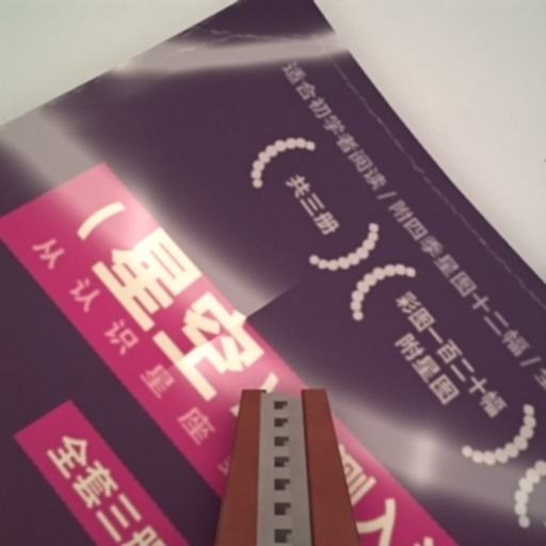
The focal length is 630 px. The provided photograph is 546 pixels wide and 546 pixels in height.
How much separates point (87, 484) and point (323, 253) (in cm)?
5.8

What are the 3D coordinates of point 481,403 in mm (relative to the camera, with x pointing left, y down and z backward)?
(-37, 23, -111)

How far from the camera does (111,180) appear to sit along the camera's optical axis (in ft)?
0.396

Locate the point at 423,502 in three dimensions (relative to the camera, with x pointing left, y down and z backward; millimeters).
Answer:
(-25, 38, -104)

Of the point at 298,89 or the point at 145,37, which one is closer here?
the point at 298,89

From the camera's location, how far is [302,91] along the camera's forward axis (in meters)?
0.131

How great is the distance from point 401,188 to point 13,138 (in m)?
0.076

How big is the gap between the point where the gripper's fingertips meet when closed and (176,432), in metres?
0.019

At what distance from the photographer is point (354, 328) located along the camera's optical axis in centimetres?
11.6

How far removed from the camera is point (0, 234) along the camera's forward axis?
4.53 inches

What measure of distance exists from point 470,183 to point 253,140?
5.0 centimetres

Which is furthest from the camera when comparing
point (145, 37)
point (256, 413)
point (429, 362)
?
point (145, 37)

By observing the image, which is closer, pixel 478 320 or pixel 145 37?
pixel 478 320

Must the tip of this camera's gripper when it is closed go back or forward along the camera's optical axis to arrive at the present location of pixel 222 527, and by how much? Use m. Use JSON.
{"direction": "back", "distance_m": 0.028}

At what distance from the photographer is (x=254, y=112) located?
5.05 inches

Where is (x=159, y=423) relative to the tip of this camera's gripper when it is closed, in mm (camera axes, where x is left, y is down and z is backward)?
(21, -1, -5)

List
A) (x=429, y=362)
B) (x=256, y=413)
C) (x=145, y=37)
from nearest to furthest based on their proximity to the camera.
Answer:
(x=256, y=413) < (x=429, y=362) < (x=145, y=37)

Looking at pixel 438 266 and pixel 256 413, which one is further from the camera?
pixel 438 266

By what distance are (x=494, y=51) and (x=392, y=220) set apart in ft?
0.202

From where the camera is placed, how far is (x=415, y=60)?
15.4 centimetres

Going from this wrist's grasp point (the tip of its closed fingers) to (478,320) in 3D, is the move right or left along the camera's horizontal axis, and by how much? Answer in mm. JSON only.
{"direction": "right", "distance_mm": 36}

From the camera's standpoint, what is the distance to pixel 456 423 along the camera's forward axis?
109 millimetres

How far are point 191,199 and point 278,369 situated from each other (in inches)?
1.44

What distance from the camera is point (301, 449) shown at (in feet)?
0.284

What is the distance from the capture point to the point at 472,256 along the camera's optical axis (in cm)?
12.2

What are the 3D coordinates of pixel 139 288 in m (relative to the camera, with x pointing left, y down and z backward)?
(0.024, 0.003, -0.115)

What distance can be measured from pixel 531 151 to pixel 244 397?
9.1 centimetres
